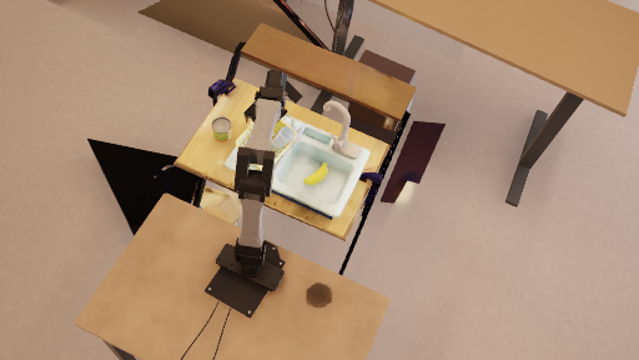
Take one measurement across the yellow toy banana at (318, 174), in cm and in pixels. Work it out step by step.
Real size ≈ 8.2 cm
Opposite edges: (307, 184), (326, 168)
Size in the image = √((326 - 307)² + (184 - 168)²) = 25 px
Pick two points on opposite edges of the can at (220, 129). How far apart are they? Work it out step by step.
Real size ≈ 8.4 cm
Opposite edges: (220, 116), (220, 142)
Size in the image = 142 - 116 = 26 px
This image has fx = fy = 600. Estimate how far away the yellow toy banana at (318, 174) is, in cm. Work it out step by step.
Distance = focal length · real size / size in the image = 600 · 8.2 / 25 = 196.8 cm
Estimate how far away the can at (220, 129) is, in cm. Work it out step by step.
Distance = focal length · real size / size in the image = 600 · 8.4 / 26 = 193.8 cm
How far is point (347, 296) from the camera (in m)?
1.785
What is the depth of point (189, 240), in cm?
182.8
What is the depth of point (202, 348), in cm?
167.4
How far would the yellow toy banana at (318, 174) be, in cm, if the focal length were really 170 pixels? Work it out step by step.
Distance = focal length · real size / size in the image = 170 · 8.2 / 25 = 55.8 cm
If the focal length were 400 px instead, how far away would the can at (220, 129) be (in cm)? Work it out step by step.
Distance = focal length · real size / size in the image = 400 · 8.4 / 26 = 129.2 cm
